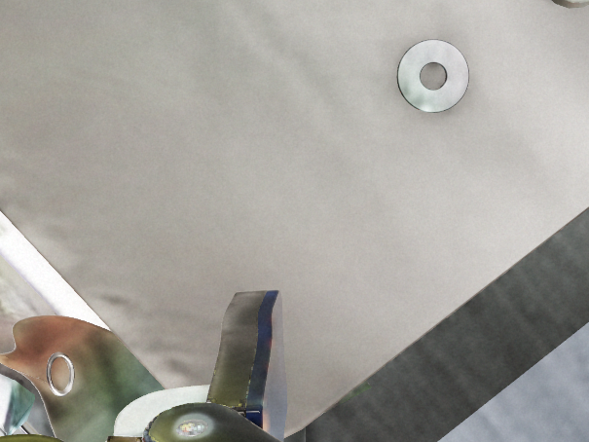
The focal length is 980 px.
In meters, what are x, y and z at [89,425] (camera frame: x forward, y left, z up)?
(1.062, 0.222, -0.222)

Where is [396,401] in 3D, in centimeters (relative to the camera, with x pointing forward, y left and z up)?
(115.2, -12.1, -21.5)

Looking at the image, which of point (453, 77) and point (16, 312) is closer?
point (453, 77)

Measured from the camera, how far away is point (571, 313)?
1.132m

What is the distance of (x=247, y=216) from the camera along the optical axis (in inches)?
10.47

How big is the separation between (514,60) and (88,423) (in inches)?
35.07

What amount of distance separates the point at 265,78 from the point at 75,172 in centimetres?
5.7

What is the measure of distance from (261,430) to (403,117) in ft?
0.537

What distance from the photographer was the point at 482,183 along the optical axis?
264 mm

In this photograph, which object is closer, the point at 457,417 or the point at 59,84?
the point at 59,84

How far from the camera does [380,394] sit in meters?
1.151

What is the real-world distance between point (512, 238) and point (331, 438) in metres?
0.930

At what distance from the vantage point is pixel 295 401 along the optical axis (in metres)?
0.274

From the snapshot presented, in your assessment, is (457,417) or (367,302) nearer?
(367,302)

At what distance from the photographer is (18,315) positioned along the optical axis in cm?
114.3

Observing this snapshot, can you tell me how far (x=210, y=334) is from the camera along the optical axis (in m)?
0.271

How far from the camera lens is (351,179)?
0.264 m
